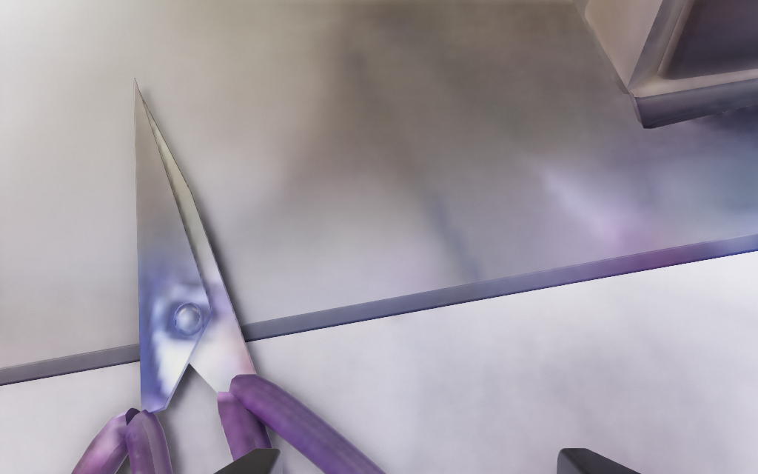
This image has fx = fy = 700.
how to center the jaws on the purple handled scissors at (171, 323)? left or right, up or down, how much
58 mm left, 4 mm up

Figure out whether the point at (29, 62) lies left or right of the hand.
left

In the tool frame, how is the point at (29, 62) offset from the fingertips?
111 mm left, 72 mm up, 118 mm forward

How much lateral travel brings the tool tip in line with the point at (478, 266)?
20 mm right

